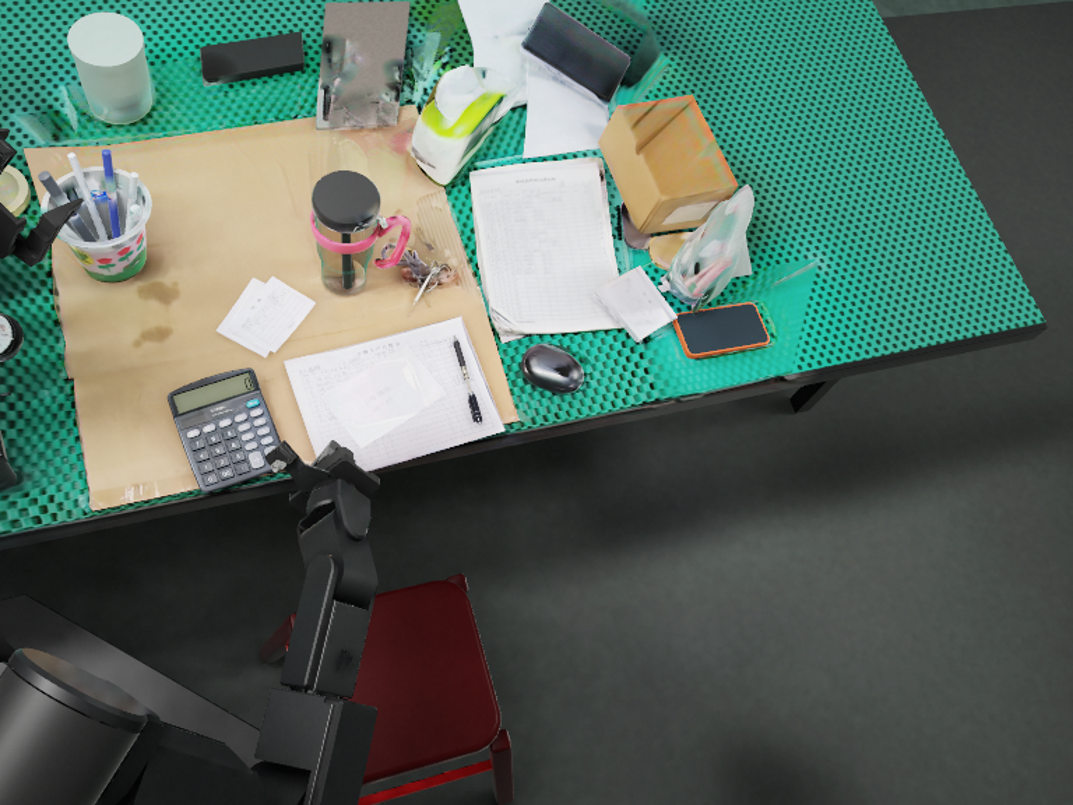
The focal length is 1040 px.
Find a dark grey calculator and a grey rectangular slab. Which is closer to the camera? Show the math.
Dark grey calculator: at (220, 428), depth: about 140.5 cm
Grey rectangular slab: at (368, 64), depth: about 174.0 cm
Depths: 140.5 < 174.0
Closer: dark grey calculator
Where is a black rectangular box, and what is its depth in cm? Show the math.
Location: (256, 56)
Opposite edges: (201, 67), (303, 51)
Apparent span = sqrt((303 - 201)^2 + (67 - 51)^2) = 103 px
True span: about 16.5 cm
Depth = focal length * true span / apparent span = 1040 * 16.5 / 103 = 166.6 cm
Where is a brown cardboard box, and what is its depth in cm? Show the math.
Location: (668, 193)
Opposite edges: (635, 103), (697, 226)
Apparent span = sqrt((697 - 635)^2 + (226 - 103)^2) = 138 px
True span: about 22.3 cm
Depth = focal length * true span / apparent span = 1040 * 22.3 / 138 = 168.1 cm
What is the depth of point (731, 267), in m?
1.60
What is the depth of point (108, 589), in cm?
204.7
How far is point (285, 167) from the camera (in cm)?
163.1
